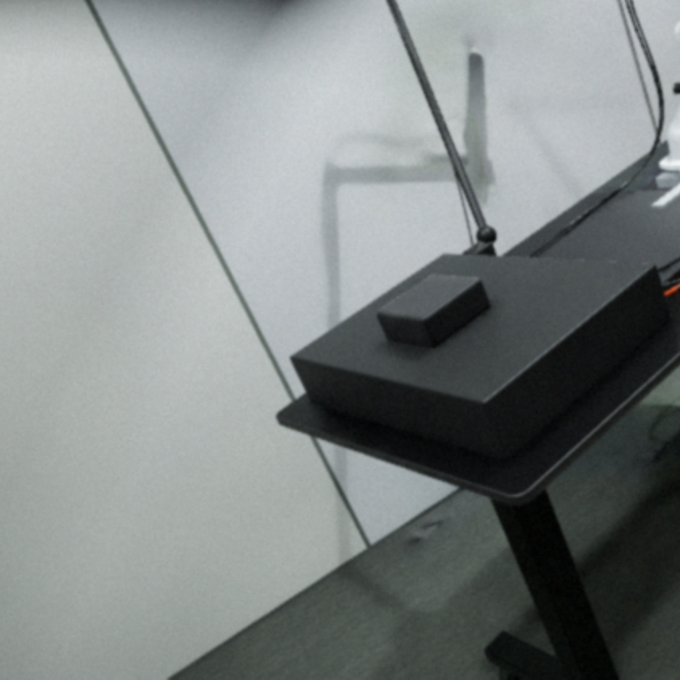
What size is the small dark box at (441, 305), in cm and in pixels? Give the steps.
Physical size: about 16.1 cm
Edges: (390, 339), (481, 279)
Apparent size = sqrt((481 - 390)^2 + (339 - 279)^2) = 109 px
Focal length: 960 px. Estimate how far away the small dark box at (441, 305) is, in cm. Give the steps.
Distance = focal length * physical size / apparent size = 960 * 16.1 / 109 = 141.8 cm
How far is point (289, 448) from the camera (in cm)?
240.2
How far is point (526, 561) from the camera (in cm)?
156.2
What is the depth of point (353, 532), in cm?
253.8
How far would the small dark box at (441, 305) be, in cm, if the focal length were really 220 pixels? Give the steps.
Distance = focal length * physical size / apparent size = 220 * 16.1 / 109 = 32.5 cm
